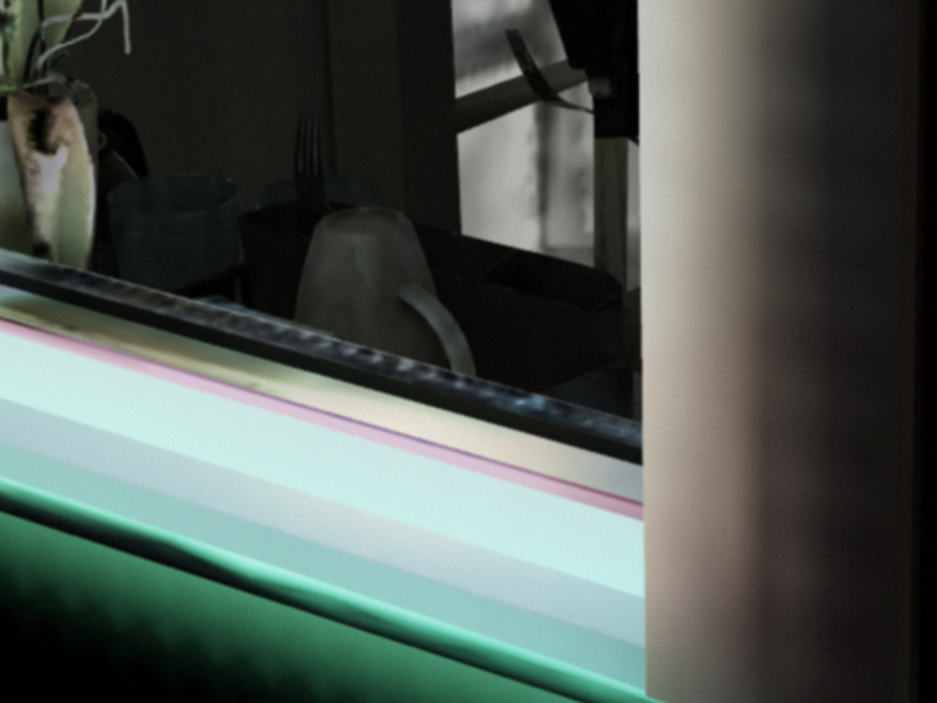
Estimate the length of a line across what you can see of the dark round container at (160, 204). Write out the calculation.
Physical span ≈ 8.6 cm
Edge pixels: (109, 204), (240, 204)
Span in pixels = 240 - 109 = 131 px
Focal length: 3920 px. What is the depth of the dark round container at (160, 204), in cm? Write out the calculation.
Distance = focal length · physical span / span in pixels = 3920 · 8.6 / 131 = 257.3 cm
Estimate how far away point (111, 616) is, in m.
1.835
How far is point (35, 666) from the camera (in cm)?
188.6
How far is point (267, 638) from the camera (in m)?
1.762
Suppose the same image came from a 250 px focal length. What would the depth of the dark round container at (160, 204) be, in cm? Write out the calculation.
Distance = focal length · physical span / span in pixels = 250 · 8.6 / 131 = 16.4 cm
